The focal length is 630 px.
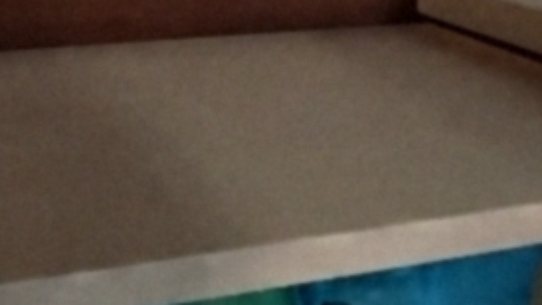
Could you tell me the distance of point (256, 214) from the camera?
0.069 metres

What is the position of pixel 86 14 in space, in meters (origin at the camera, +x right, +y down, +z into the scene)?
(-0.039, -0.029, 0.130)

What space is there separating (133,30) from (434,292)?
8.1 centimetres

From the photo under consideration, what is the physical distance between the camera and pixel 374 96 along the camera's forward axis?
0.354ft

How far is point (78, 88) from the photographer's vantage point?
10.6cm

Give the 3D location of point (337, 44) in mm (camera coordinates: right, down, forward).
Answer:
(14, -23, 139)

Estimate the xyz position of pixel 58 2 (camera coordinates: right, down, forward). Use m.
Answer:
(-0.044, -0.031, 0.127)

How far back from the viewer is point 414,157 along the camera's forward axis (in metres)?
0.085

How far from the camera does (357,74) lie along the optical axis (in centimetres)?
11.9

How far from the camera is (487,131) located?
3.73 inches

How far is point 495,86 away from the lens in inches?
4.52

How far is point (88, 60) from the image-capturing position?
0.122m

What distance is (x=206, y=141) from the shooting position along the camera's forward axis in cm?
8.7
